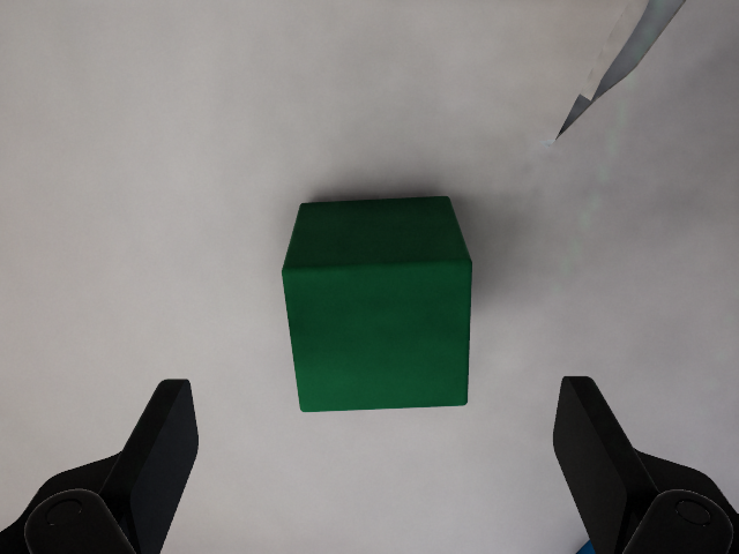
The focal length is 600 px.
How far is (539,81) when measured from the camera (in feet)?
0.59

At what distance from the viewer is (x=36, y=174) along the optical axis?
0.20 metres

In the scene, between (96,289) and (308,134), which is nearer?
(308,134)

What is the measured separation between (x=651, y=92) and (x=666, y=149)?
0.02 meters

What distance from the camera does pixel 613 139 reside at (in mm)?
195

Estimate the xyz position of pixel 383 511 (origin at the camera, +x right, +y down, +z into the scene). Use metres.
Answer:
(0.006, 0.103, 0.262)

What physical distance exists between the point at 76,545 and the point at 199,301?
133 mm

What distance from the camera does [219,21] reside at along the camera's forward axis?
17.8 centimetres

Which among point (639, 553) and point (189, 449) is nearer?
point (639, 553)

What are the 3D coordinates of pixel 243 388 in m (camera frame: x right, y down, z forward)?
(-0.050, 0.044, 0.234)

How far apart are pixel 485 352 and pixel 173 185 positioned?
0.421 feet

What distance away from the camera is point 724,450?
249mm

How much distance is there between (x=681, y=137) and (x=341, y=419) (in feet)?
0.53

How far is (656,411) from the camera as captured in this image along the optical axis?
240 mm

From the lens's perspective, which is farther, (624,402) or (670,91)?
(624,402)

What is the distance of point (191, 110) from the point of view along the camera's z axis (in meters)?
0.19

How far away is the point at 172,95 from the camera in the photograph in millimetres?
187
